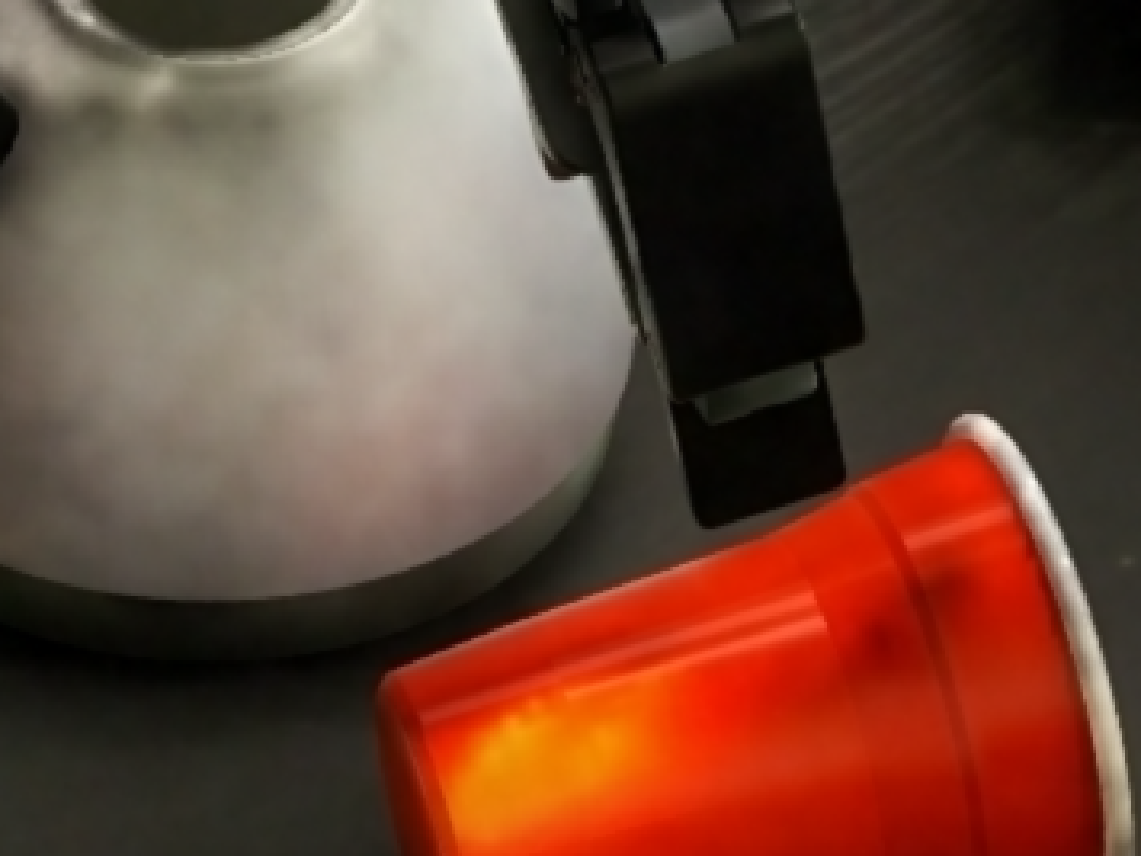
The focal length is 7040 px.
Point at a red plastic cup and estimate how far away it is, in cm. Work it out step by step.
Pixel: (626, 838)
Endpoints: (394, 827), (1098, 650)
Apparent span = sqrt((1098 - 394)^2 + (827 - 650)^2) = 726 px
Physical span: about 10.9 cm
Depth = focal length * physical span / apparent span = 7040 * 10.9 / 726 = 105.7 cm
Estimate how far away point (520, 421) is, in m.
1.10
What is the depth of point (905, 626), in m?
1.03
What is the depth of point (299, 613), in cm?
110.5
